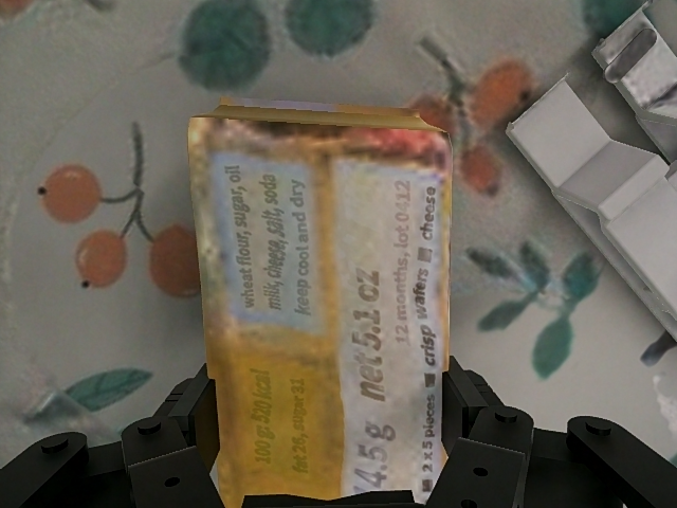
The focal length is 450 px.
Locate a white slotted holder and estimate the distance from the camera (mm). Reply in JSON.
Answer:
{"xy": [644, 237], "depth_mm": 158}

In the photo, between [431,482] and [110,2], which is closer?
[431,482]

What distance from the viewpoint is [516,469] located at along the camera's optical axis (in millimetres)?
78

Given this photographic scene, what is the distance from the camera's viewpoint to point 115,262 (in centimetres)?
17.7

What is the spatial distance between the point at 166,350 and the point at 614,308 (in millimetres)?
183

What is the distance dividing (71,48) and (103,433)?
152mm

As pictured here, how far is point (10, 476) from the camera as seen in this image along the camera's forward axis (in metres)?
0.087

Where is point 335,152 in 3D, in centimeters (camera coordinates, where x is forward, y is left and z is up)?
(12.2, 0.1, 2.7)

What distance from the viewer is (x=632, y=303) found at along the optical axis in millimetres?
183

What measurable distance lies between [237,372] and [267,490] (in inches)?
1.54

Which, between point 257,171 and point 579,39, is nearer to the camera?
point 257,171

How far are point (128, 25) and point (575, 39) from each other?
0.167m

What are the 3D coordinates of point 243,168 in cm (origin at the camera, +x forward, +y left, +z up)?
(12.2, 2.6, 2.3)

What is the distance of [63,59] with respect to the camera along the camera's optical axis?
0.167 m

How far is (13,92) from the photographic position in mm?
169

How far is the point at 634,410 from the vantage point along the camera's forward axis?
7.44 inches

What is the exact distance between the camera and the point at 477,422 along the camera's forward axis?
0.102 metres

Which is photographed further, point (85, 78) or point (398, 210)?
point (85, 78)
